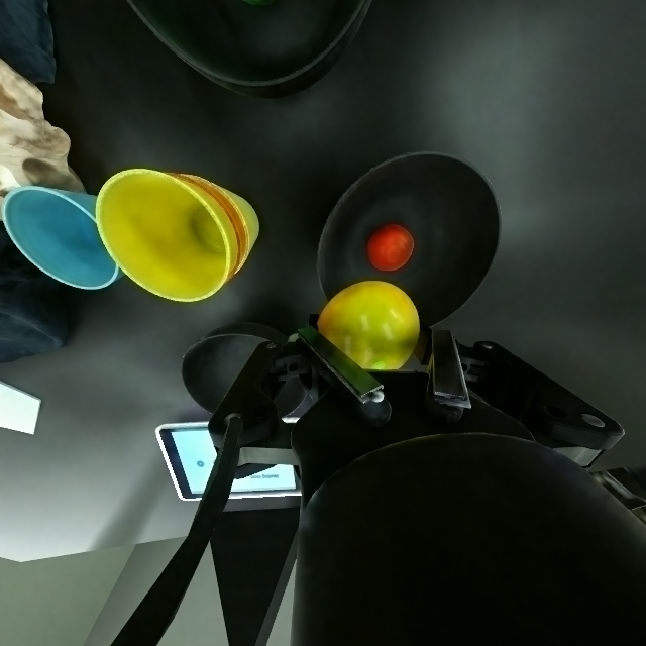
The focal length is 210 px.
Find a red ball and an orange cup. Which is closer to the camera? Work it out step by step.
Red ball: at (388, 238), depth: about 21.2 cm
Orange cup: at (211, 191), depth: about 13.6 cm
Depths: 13.6 < 21.2
Answer: orange cup
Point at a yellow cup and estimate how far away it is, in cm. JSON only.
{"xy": [138, 208], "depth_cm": 14.4}
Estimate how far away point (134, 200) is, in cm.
13.7
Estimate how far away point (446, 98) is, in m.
0.190
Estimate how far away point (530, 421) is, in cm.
7.9
